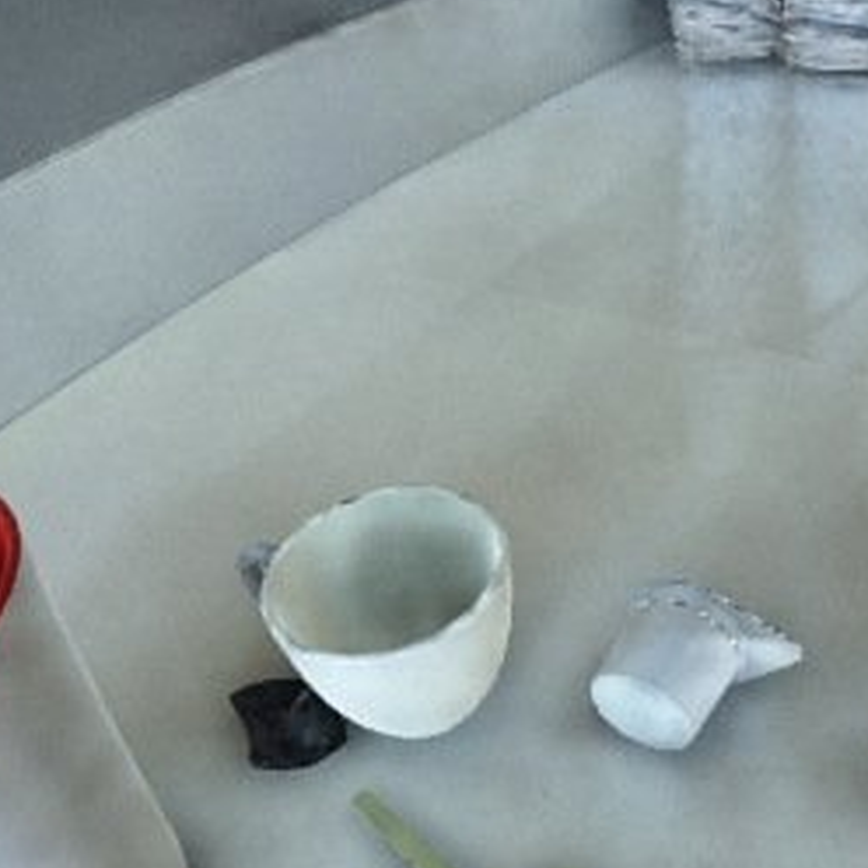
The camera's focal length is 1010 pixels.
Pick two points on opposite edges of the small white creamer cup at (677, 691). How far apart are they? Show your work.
Real size: about 4.2 cm
Endpoints: (646, 745), (731, 602)
Apparent size = sqrt((731 - 646)^2 + (745 - 602)^2) = 166 px
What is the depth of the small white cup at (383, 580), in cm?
26.8
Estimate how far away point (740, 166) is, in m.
0.541
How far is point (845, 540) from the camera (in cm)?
29.3
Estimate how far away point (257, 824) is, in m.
0.244
